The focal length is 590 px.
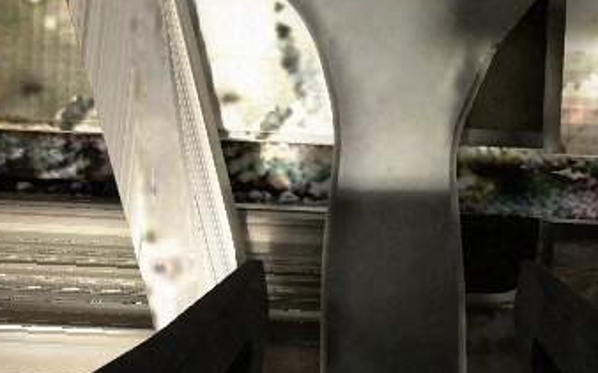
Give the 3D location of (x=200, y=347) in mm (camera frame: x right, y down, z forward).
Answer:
(-12, 21, 81)

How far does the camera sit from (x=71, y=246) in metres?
0.15

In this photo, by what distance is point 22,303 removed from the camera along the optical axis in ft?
0.51

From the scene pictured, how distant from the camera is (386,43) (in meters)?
0.12

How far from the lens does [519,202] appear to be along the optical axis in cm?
14.4

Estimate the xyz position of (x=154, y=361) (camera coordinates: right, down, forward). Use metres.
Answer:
(-0.017, 0.021, 0.077)

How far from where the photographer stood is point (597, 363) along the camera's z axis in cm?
7.1

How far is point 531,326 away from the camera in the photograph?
100 mm

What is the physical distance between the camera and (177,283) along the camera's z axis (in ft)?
0.45

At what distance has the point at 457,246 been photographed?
4.71 inches

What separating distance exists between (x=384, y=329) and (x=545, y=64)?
79 millimetres

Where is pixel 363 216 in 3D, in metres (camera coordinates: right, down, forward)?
(0.014, 0.006, 0.121)

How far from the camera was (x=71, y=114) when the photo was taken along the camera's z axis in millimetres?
147

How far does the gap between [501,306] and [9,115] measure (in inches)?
4.78

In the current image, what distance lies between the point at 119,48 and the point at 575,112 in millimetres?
102
